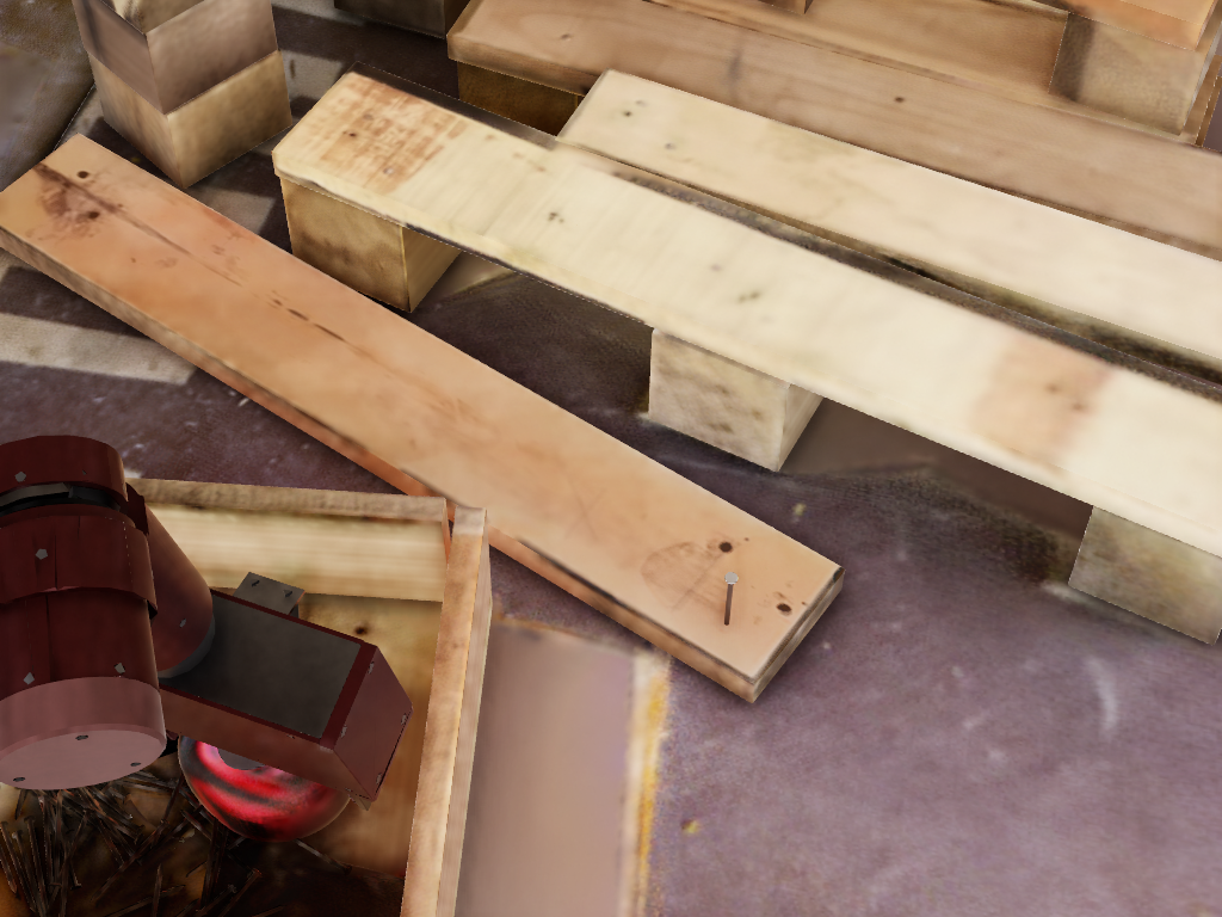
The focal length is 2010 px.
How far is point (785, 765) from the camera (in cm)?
99.6
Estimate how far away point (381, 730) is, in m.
0.812
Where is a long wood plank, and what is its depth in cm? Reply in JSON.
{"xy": [253, 313], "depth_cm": 114.9}
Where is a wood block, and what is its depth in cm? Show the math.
Location: (196, 152)
Opposite edges: (105, 120), (290, 117)
Apparent size = sqrt((290 - 105)^2 + (120 - 117)^2) = 185 px
Actual size: about 11.7 cm
Distance = focal length * actual size / apparent size = 2010 * 11.7 / 185 = 127.1 cm
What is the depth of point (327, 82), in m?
1.298
